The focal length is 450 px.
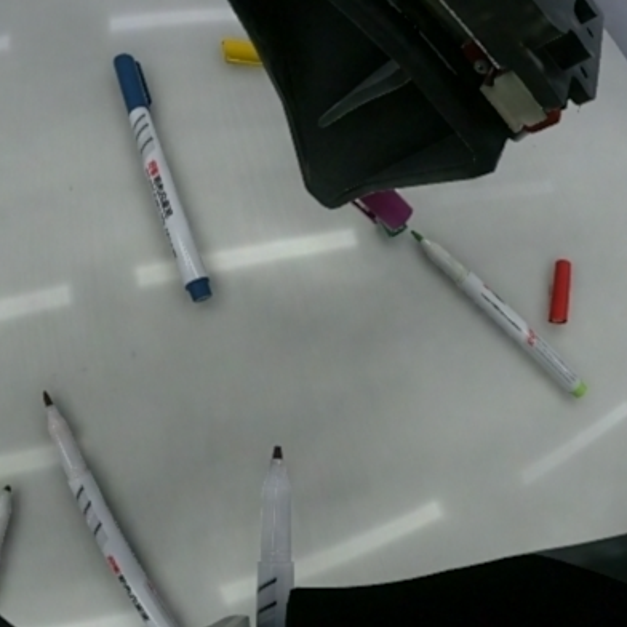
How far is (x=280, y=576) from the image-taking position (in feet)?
0.338

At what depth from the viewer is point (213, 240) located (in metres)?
0.195

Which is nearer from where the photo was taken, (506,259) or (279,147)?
(279,147)

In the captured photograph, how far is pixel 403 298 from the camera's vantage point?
214 millimetres

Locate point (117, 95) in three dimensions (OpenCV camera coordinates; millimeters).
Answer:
(-103, -113, 201)

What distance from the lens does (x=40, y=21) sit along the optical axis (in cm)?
19.9

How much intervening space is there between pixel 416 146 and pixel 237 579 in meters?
0.169

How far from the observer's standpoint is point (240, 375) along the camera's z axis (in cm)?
18.3

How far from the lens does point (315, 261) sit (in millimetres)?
206

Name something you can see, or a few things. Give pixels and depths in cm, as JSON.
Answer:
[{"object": "blue pen cap", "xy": [135, 75], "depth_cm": 19.3}, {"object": "red pen cap", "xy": [557, 287], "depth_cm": 23.6}]

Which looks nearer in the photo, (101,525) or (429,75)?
(429,75)

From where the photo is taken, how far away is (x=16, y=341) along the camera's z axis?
159mm

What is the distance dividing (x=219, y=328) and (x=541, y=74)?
0.158m

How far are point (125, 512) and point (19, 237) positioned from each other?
126 millimetres

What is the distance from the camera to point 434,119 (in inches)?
3.52

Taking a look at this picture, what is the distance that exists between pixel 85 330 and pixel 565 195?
30.2cm

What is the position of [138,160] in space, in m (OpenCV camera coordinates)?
(-0.084, -0.072, 0.195)

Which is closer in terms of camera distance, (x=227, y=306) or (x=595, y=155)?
(x=227, y=306)
